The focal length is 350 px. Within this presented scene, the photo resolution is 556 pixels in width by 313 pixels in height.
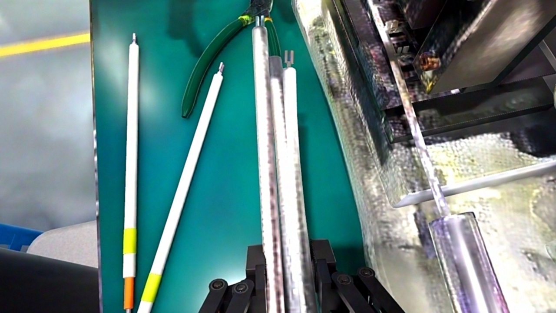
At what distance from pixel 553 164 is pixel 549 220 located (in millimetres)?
38

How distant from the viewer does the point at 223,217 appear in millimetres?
254

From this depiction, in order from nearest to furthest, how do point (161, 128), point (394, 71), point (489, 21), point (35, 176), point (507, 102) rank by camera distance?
point (489, 21)
point (394, 71)
point (507, 102)
point (161, 128)
point (35, 176)

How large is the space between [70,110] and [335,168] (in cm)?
122.9

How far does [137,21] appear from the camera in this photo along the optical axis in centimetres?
32.4

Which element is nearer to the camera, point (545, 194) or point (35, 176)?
point (545, 194)

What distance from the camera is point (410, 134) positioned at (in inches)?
8.14

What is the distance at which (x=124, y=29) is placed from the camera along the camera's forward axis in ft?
1.051

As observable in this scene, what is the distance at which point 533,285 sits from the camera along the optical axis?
0.696 feet

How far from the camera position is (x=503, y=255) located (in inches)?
8.63

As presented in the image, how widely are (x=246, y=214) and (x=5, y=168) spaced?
4.027 feet

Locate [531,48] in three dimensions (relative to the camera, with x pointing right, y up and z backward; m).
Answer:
(0.120, 0.051, -0.168)

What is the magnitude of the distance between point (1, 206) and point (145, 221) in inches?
44.55

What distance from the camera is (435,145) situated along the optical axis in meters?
0.213

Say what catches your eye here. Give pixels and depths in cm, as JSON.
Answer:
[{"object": "white rods", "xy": [309, 284], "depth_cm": 15.6}, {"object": "cutting pliers", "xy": [211, 50], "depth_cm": 29.9}]

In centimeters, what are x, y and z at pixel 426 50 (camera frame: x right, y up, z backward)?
(6.9, 4.9, -16.4)

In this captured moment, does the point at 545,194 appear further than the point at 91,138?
No

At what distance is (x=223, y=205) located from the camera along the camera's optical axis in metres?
0.257
